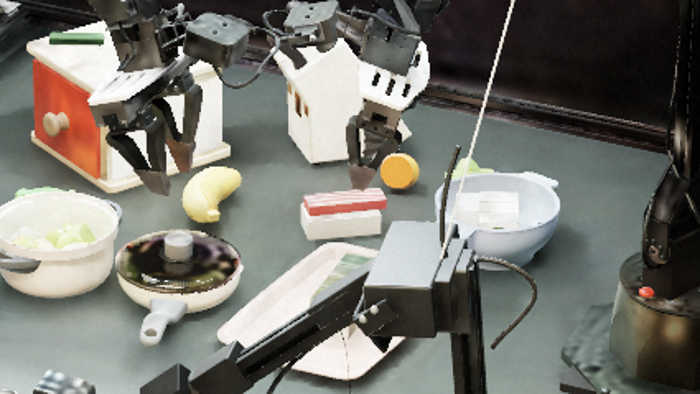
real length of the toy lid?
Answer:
12 centimetres.
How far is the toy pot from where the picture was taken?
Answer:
266 centimetres.
